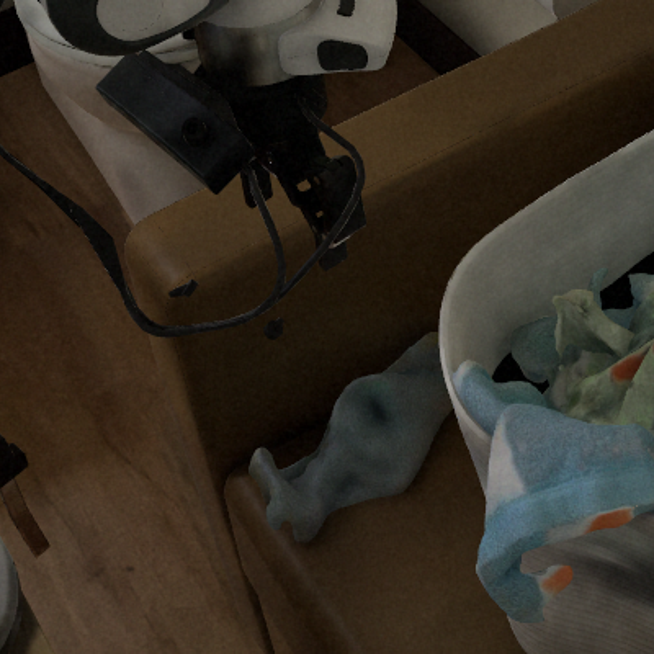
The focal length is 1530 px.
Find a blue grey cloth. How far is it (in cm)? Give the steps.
Pixel: (370, 419)
Opposite edges: (336, 402), (396, 495)
Apparent size = √((396 − 336)² + (495 − 402)²) = 111 px
Real size ≈ 10.3 cm
Depth = focal length × real size ÷ apparent size = 1530 × 10.3 ÷ 111 = 142.0 cm
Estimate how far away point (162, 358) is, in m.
1.390
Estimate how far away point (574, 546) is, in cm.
102.8
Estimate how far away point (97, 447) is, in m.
2.086
